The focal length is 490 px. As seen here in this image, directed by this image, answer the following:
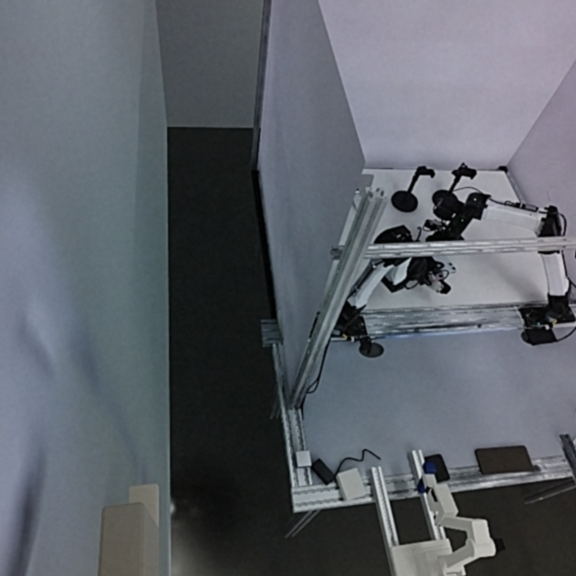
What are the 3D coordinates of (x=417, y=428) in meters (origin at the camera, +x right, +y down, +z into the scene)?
(0.396, 0.429, 1.492)

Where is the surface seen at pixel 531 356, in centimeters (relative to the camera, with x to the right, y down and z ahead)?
(84.2, 23.6, 169.0)

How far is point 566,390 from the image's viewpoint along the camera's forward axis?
1.633 metres

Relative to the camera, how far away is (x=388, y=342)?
164.7 cm

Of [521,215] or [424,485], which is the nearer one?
[424,485]

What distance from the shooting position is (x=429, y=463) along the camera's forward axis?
1.285 m

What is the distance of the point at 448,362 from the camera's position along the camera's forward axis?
163.4cm

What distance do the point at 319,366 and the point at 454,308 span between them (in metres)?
0.580

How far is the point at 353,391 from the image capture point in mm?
1533

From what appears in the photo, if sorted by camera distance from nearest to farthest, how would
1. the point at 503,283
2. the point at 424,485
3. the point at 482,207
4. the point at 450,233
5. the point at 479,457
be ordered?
the point at 424,485 → the point at 479,457 → the point at 482,207 → the point at 450,233 → the point at 503,283

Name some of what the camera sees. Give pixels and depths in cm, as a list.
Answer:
- small white box [356, 490]: 134.0 cm
- flat dark block [505, 460]: 146.0 cm

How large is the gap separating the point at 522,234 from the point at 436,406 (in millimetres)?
920

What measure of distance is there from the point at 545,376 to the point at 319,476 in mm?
864

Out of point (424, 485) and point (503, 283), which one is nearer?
point (424, 485)

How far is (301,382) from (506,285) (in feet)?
3.313

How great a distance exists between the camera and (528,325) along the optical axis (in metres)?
1.755

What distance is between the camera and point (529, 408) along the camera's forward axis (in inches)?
62.12

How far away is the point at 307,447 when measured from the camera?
1.416 metres
